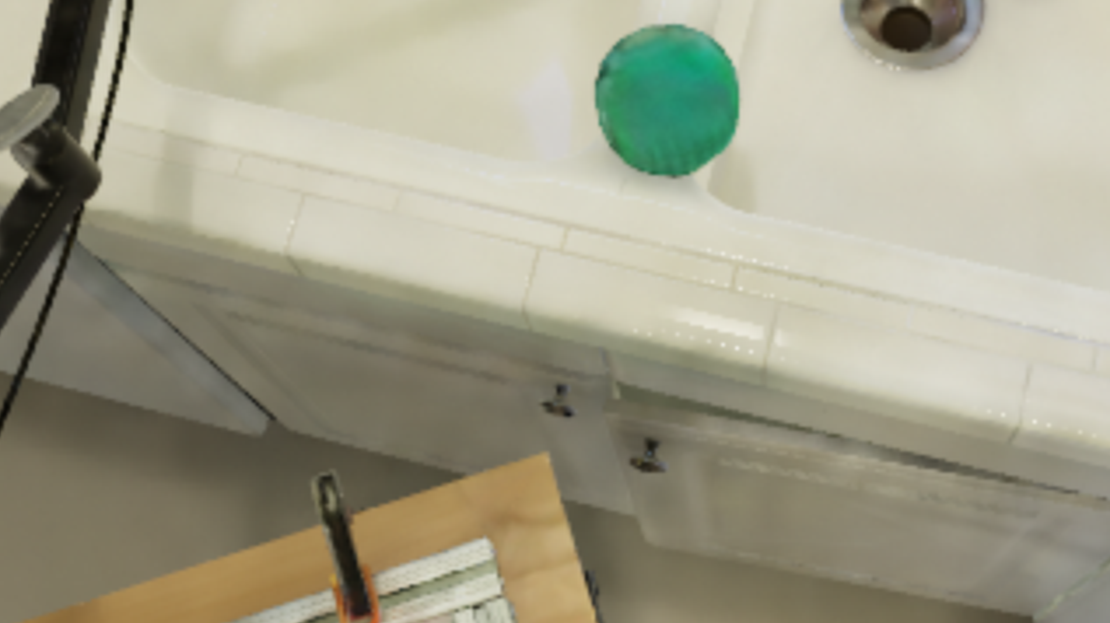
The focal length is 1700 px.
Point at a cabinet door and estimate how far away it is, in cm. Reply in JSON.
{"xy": [940, 519], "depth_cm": 136.7}
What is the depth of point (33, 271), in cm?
79.0
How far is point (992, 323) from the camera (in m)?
1.049
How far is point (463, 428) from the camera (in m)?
1.594
